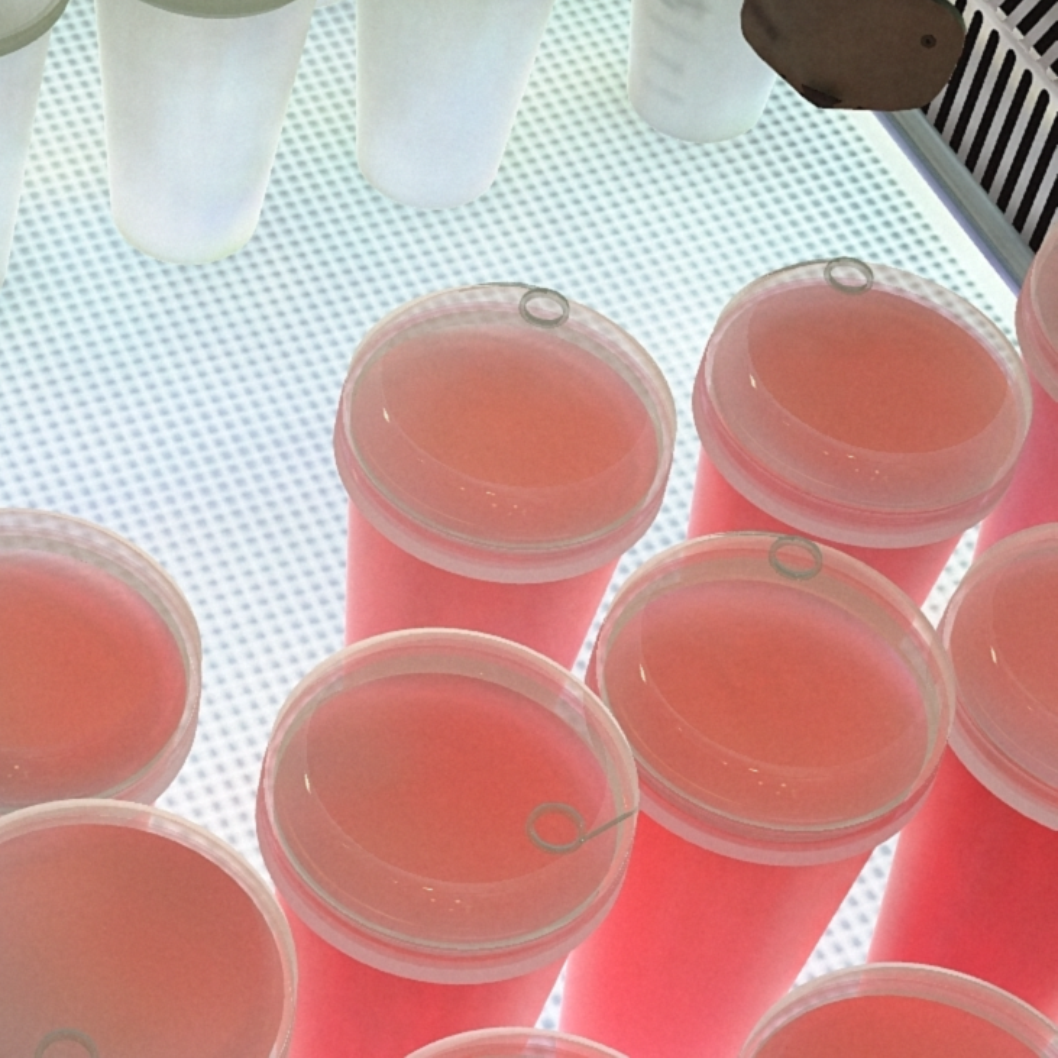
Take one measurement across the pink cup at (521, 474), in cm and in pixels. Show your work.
Real span ≈ 8.8 cm
Edge pixels: (334, 453), (665, 490)
Span in pixels = √((665 - 334)² + (490 - 453)²) = 333 px
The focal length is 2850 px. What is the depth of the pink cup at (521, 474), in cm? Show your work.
Distance from the camera = focal length × real span / span in pixels = 2850 × 8.8 / 333 = 75.3 cm
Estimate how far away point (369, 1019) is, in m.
0.694
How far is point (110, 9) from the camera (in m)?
0.967
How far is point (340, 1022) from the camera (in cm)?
70.3
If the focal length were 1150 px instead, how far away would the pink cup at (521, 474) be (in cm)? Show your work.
Distance from the camera = focal length × real span / span in pixels = 1150 × 8.8 / 333 = 30.4 cm
